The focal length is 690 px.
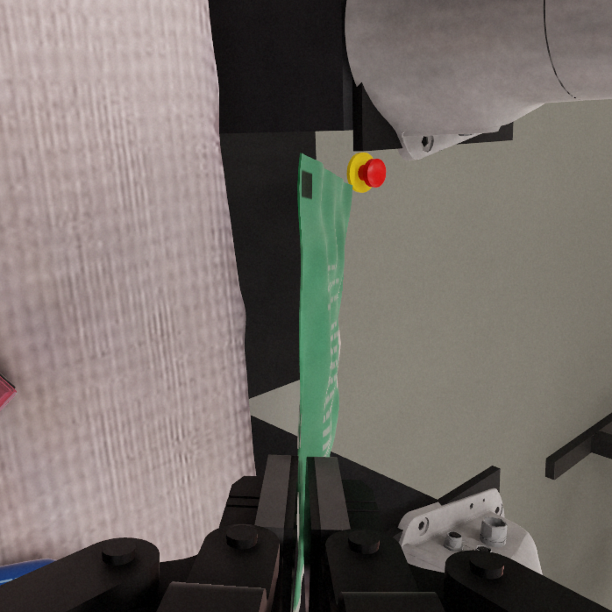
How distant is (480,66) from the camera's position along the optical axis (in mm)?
430

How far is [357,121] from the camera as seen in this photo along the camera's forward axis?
1.625 feet

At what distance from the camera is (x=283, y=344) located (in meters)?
1.257

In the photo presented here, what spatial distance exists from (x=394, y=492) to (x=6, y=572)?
1.406ft

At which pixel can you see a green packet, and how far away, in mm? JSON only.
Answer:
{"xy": [319, 413], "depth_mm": 165}

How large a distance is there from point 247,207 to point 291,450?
1.601 feet

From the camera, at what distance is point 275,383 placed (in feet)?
4.134

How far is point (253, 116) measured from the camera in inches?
22.17

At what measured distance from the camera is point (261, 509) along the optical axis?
0.123 metres

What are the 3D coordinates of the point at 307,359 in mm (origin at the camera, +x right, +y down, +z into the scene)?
(0, 12, 155)

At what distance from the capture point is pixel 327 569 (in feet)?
0.347

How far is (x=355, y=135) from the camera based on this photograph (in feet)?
1.638

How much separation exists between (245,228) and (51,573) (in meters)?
1.069

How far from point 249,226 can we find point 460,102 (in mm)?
723

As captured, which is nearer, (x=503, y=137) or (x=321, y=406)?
(x=321, y=406)

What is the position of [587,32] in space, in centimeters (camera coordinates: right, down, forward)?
(15.4, -14.9, 37.3)

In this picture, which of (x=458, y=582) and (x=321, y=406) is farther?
(x=321, y=406)

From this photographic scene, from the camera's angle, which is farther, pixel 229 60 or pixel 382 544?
pixel 229 60
